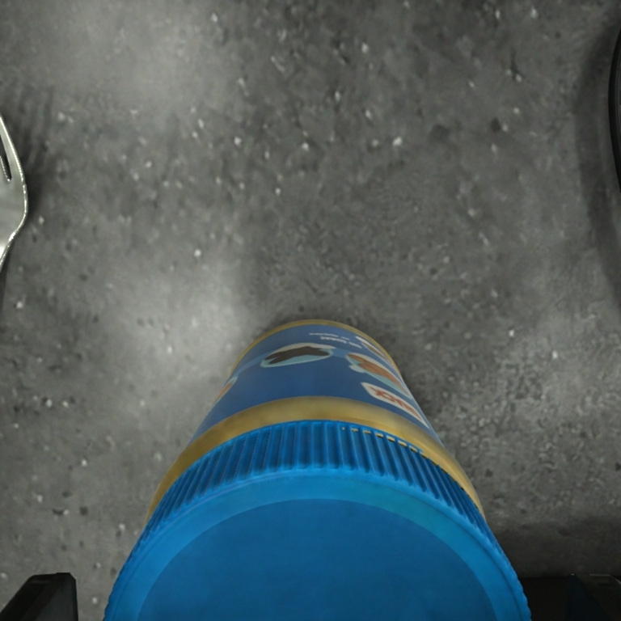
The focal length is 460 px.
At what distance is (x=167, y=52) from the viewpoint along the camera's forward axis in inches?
6.95

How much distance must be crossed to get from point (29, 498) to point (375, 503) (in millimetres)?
199

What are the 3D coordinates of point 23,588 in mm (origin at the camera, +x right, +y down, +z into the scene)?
(-47, 45, 75)

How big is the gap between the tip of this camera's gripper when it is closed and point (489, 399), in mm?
128

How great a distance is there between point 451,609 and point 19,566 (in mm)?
219

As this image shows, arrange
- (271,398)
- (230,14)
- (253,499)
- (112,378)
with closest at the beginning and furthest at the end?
(253,499), (271,398), (230,14), (112,378)

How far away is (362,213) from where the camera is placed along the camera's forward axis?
18.6 centimetres

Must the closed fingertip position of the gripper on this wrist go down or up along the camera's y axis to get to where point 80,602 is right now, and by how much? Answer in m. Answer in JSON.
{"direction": "down", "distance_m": 0.083}

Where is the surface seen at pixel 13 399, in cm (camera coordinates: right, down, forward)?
(-12.8, 3.8, 19.9)

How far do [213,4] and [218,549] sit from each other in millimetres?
184

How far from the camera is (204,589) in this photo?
7.5 cm

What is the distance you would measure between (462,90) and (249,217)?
3.79 inches

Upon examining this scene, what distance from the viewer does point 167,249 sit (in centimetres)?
18.9

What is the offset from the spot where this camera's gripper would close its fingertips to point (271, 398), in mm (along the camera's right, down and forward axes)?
(-10, -34, 5)

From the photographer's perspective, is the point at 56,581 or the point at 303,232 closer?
the point at 56,581

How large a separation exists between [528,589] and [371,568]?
17.1 cm

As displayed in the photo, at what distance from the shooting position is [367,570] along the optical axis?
75 mm

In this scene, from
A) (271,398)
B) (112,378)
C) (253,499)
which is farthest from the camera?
(112,378)

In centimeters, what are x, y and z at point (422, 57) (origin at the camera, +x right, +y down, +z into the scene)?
(4.3, -9.7, 17.7)

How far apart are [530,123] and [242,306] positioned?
0.135 meters

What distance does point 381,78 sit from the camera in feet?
0.584

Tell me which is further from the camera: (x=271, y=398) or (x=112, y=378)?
(x=112, y=378)

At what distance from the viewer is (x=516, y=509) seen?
20.6 centimetres

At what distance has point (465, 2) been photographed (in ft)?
0.569

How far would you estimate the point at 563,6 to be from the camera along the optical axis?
0.174m

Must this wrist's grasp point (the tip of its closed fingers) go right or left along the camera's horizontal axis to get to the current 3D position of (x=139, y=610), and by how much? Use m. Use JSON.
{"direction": "left", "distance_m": 0.029}

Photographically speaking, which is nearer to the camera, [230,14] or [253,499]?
[253,499]
